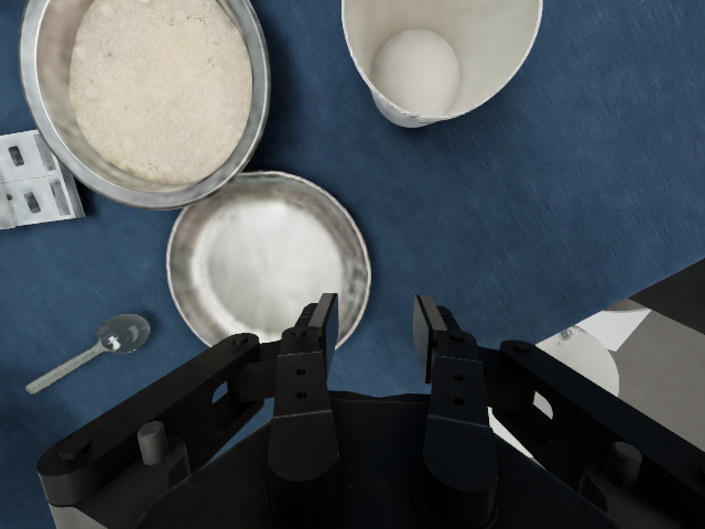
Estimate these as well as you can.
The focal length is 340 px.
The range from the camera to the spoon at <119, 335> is 25.9 centimetres.
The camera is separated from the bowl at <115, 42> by 18.9 centimetres.
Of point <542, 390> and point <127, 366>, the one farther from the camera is point <127, 366>.
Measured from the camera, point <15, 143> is 22.4 centimetres away.
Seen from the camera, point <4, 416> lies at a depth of 28.7 centimetres.
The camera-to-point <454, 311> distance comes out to 24.0 centimetres.
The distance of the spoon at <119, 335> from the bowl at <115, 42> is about 19.6 centimetres.
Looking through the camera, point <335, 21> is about 20.1 centimetres away.
